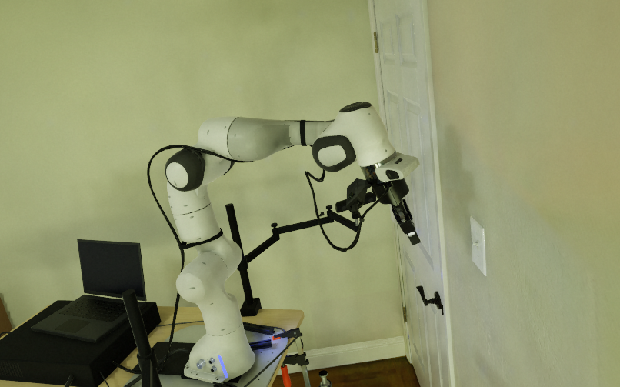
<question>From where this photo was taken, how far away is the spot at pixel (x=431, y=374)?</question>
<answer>1.98 m</answer>
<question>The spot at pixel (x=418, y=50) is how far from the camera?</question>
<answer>1.33 m</answer>
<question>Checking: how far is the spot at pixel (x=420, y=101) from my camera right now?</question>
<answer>1.40 m</answer>
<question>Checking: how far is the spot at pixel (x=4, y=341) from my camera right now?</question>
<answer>1.61 m</answer>
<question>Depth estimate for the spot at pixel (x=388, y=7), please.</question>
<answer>1.66 m</answer>
